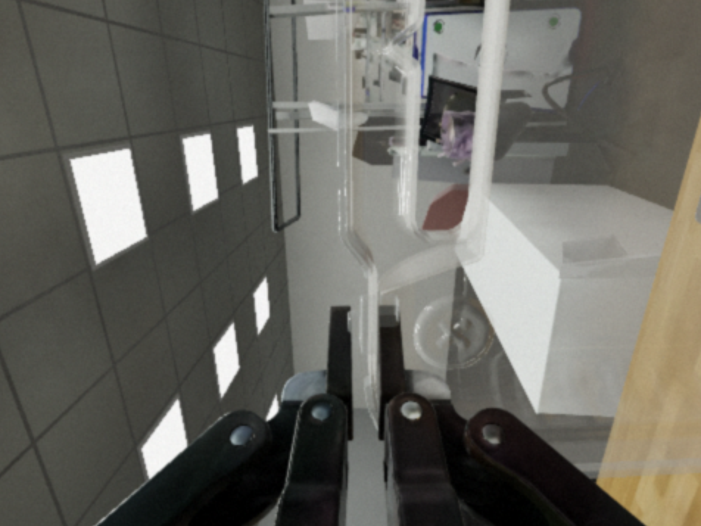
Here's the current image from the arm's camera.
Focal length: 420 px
Input: Nearer to camera: the spot at pixel (421, 484), or the spot at pixel (329, 391)? Return JSON.
Output: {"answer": "spot at pixel (421, 484)"}
Input: Nearer to camera: the spot at pixel (670, 510), or the spot at pixel (393, 447)? Return JSON.
Output: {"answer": "spot at pixel (393, 447)"}
Input: Can you estimate how far the spot at pixel (329, 391) is from the spot at pixel (289, 488)? I need it in inches. Return JSON.
Output: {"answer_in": 1.2}
Input: what depth is the spot at pixel (265, 430) at
I need it in inches. Return JSON.
Output: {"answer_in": 3.8}
